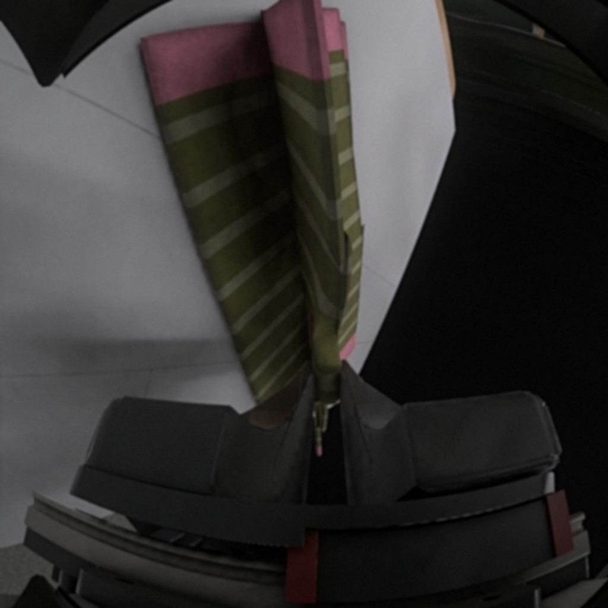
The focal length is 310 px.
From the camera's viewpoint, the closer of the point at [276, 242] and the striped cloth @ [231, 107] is the striped cloth @ [231, 107].
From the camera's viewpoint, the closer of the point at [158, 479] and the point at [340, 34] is the point at [158, 479].
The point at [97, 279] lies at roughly 90 millimeters from the camera.
